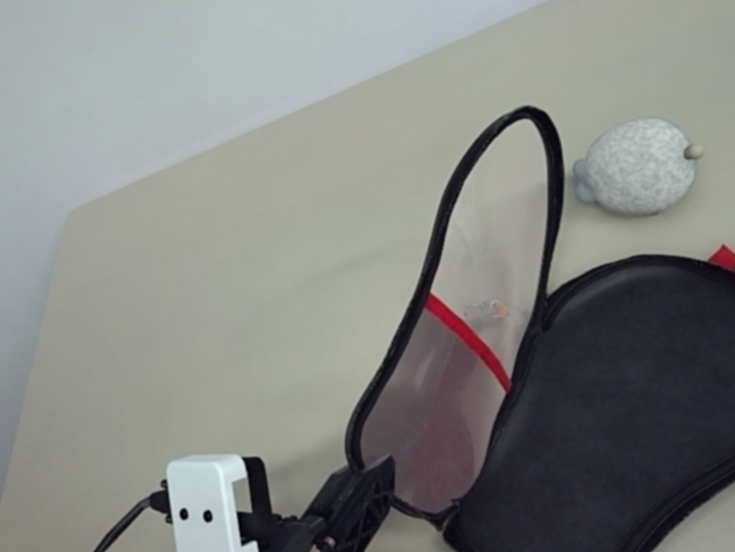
Let me know the depth of the black table tennis paddle case located at (567, 431). Tell me briefly.

Roughly 480 millimeters.

Now find how far the black table tennis paddle case located at (567, 431) is from the point at (726, 132). Tell me briefly.

I get 341 millimeters.

please estimate depth for the point at (726, 132)
Tell me briefly.

That's 637 millimeters.

Need the farther of the point at (340, 277) and the point at (39, 538) from the camera. Tell me briefly.

The point at (340, 277) is farther.

what depth is the point at (312, 295) at
Tell me briefly.

Somewhere near 662 millimeters.

Need to know the nearer one: the point at (360, 511) or the point at (585, 324). Tell me briefly.

Going with the point at (360, 511).

Distance, the point at (39, 538) to the point at (585, 324)? Tell me briefly.

~467 millimeters

Work out how far the point at (216, 167) is from the camera's viewpoint. Tell me briefly.

That's 904 millimeters.

